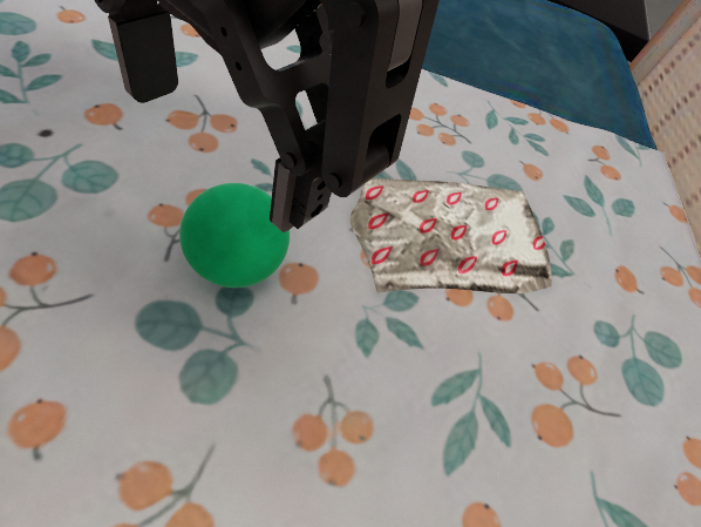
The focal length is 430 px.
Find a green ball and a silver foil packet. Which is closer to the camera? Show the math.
Green ball: pixel (217, 252), depth ≈ 23.2 cm
Silver foil packet: pixel (495, 228), depth ≈ 35.6 cm
Depths: 23.2 < 35.6
Answer: green ball
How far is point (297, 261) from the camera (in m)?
0.298
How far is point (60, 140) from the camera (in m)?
0.303
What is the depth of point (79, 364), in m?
0.229
